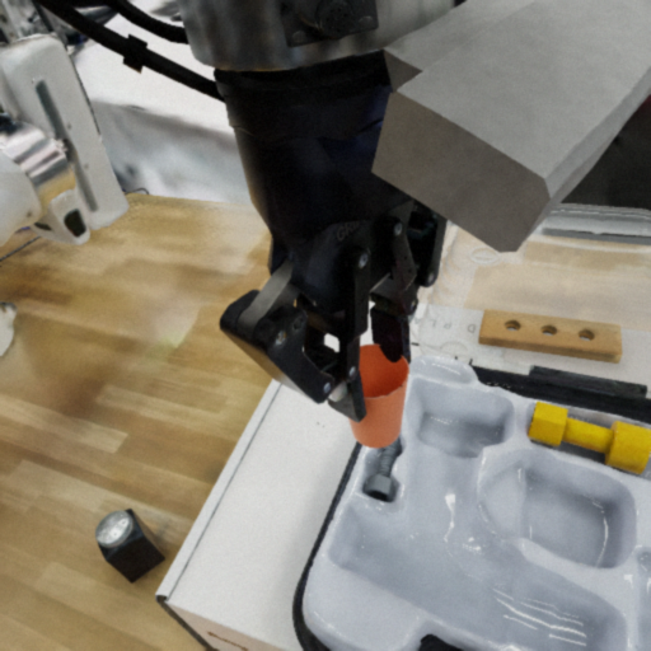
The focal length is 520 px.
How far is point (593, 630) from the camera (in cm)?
27.9
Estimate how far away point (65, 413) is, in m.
0.64
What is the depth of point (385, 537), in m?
0.33
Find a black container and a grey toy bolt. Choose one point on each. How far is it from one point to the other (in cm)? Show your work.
Black container: at (123, 532), depth ≈ 44.2 cm
Grey toy bolt: at (378, 488), depth ≈ 32.5 cm
Gap in the image plane ≈ 21.7 cm
Depth gap = 44.2 − 32.5 = 11.7 cm
Total distance = √(gap in the image plane² + depth gap²) = √(21.7² + 11.7²) = 24.7 cm
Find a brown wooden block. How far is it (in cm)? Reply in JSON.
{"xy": [493, 327], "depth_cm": 46.7}
